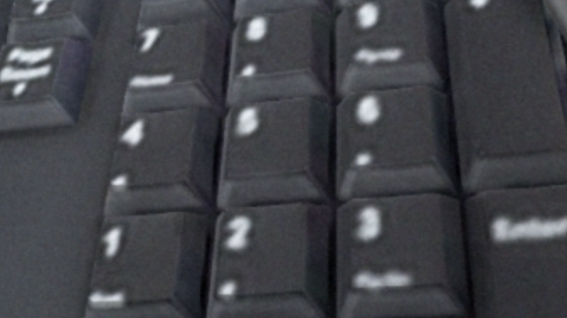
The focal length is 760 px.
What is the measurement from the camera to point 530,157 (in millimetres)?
108

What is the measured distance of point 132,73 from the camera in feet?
0.434

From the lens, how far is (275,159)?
4.62 inches

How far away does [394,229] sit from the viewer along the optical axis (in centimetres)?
10.7

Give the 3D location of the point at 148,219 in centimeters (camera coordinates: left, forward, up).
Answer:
(2.0, 11.7, -0.9)

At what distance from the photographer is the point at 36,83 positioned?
137 mm

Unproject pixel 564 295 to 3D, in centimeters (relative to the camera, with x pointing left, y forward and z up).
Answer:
(-3.6, 9.8, -1.7)

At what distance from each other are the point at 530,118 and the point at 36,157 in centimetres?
8.3

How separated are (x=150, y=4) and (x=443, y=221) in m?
0.069

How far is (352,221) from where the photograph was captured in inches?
4.29

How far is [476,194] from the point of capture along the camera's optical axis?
4.44 inches

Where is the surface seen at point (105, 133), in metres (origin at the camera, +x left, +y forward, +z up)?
(0.031, 0.134, 0.005)

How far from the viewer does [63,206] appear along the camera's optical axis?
5.06 inches

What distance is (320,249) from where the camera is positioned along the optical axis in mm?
111
